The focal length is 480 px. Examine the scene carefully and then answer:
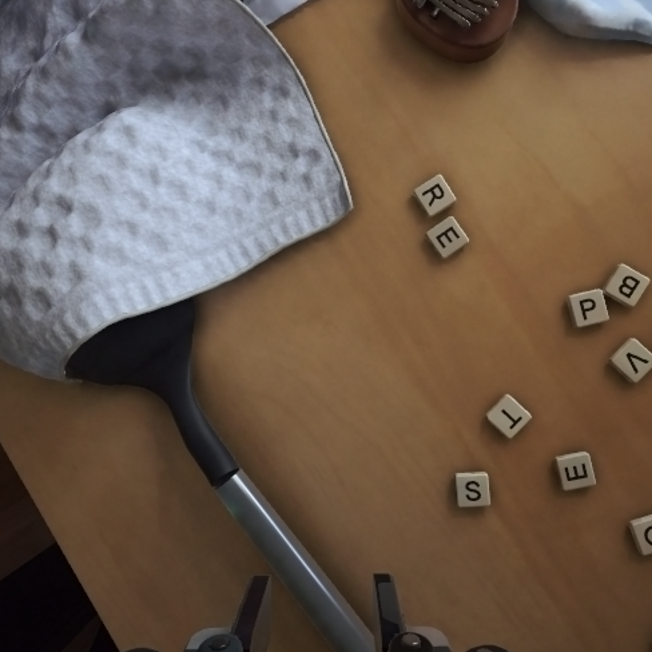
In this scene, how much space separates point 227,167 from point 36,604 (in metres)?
0.552

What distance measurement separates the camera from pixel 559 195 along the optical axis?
0.273m

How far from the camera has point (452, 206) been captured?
280 millimetres

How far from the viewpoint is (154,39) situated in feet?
0.892

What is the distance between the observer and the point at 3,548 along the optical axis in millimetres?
1134

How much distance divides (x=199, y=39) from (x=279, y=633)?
351 millimetres

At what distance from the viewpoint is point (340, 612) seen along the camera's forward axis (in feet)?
0.879

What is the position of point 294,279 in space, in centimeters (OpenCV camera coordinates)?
(-1.9, -2.8, 29.2)

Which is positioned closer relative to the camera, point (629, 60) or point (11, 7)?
point (629, 60)

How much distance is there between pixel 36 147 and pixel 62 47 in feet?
0.195

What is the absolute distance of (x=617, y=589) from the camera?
272mm

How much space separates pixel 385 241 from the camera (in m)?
0.285

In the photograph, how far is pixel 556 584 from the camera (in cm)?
27.6

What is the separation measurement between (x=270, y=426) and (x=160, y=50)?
230 mm

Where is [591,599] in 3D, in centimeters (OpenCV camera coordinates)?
(15.2, 15.6, 27.4)

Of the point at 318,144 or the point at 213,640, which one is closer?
the point at 213,640

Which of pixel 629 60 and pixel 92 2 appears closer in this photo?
pixel 629 60
